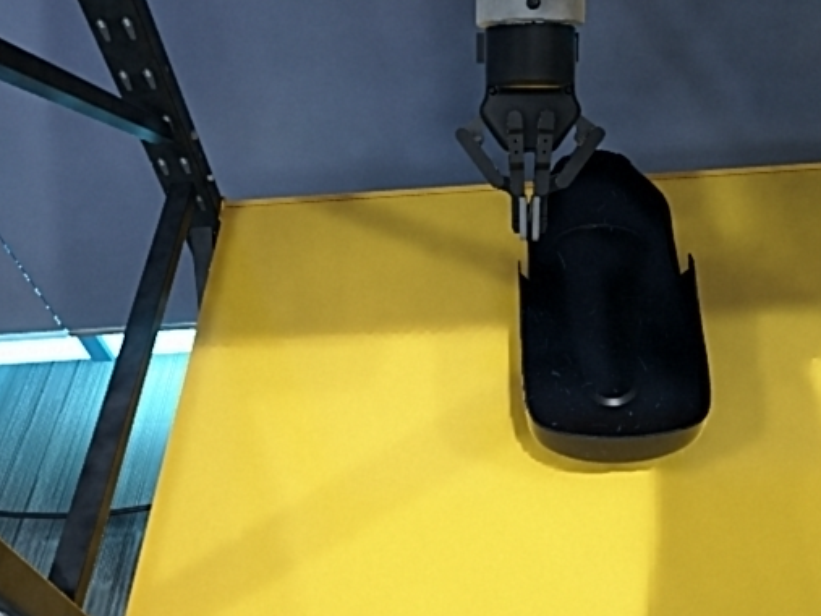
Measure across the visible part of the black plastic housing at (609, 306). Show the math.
True size ≈ 14.6 cm
Edge pixels: (520, 316), (697, 298)
Apparent size = √((697 − 520)² + (316 − 298)²) = 178 px
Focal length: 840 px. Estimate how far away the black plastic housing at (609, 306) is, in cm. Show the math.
Depth = focal length × true size / apparent size = 840 × 14.6 / 178 = 68.9 cm
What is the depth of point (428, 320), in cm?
79.0
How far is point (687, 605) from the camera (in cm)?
60.9
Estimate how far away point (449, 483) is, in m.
0.681
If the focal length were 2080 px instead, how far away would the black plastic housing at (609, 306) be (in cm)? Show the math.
Depth = focal length × true size / apparent size = 2080 × 14.6 / 178 = 170.6 cm
